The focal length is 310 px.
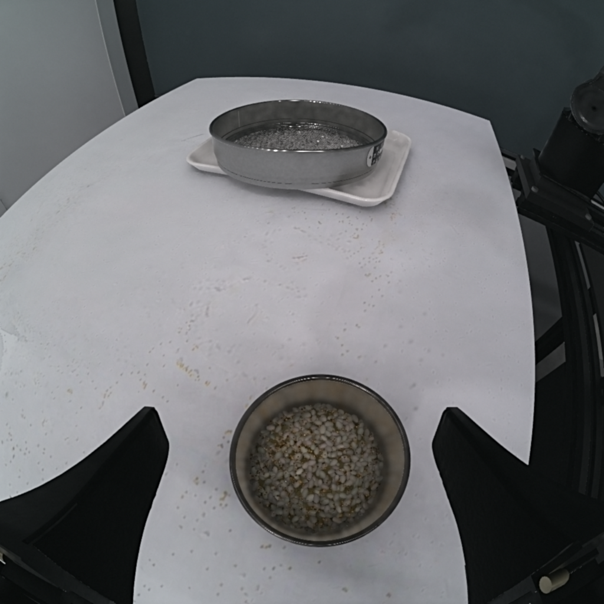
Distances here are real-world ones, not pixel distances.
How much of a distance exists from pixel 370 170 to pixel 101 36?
112.4 cm

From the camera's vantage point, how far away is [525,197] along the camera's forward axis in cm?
32.2

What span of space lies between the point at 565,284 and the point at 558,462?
290 millimetres

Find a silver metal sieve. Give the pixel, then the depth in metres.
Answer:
(280,161), 0.261 metres

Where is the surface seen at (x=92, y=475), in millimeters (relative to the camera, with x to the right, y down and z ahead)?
(-55, 46, 60)

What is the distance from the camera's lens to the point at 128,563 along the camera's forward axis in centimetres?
6.0

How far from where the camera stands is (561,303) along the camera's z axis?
0.951ft

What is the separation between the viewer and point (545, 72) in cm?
42.2

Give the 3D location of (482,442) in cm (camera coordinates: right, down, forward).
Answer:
(5.4, 4.2, 7.6)

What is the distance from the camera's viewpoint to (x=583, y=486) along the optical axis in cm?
15.1

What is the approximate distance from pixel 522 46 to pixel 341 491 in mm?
874

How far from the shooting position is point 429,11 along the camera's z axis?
0.447 metres

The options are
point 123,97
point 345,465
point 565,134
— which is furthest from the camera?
point 123,97

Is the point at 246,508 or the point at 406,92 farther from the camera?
the point at 406,92

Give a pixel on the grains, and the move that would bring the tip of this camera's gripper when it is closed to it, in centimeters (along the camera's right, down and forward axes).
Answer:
[354,487], offset (2.6, 4.5, 3.1)

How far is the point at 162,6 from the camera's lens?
1.984ft

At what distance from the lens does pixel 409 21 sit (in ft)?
1.601

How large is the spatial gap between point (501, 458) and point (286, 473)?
3.94 inches

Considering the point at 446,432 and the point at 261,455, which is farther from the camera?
the point at 261,455
